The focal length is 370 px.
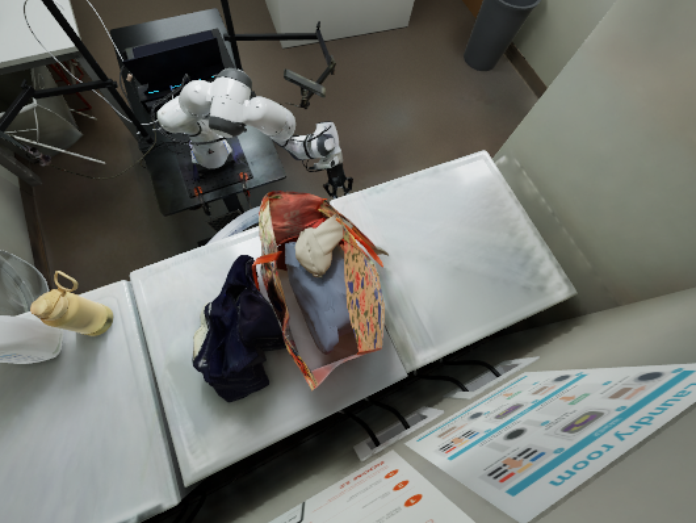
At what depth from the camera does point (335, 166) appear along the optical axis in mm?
1544

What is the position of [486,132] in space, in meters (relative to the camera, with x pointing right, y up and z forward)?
(1.105, 1.056, 2.890)

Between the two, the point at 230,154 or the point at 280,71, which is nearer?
the point at 230,154

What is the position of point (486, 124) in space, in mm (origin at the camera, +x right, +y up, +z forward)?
(1116, 1131, 2914)

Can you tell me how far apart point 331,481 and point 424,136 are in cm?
247.8

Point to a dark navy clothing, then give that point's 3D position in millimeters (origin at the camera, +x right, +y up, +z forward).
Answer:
[243,377], at (-277, -298, 1005)

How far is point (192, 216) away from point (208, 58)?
108.6 cm

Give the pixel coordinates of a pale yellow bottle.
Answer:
[96, 316]

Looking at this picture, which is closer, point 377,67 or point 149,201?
point 149,201

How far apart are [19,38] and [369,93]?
214.8cm

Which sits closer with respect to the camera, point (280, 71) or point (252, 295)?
point (252, 295)

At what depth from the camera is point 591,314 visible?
143.7 centimetres

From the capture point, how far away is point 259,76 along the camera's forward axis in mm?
2867

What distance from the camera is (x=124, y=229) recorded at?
2.403m

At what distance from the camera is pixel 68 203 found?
7.952ft

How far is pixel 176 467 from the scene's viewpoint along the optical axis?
1099mm

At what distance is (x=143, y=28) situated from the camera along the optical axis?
77.31 inches

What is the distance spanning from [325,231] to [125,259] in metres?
1.873

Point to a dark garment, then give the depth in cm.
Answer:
(263, 333), 99.6 cm

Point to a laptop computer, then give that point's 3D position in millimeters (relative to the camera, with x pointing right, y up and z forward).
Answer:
(198, 57), at (-693, 957, 1646)

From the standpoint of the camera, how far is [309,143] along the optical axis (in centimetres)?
142.6

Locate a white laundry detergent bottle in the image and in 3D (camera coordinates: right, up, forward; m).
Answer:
[3, 335], at (-0.834, -0.172, 0.912)
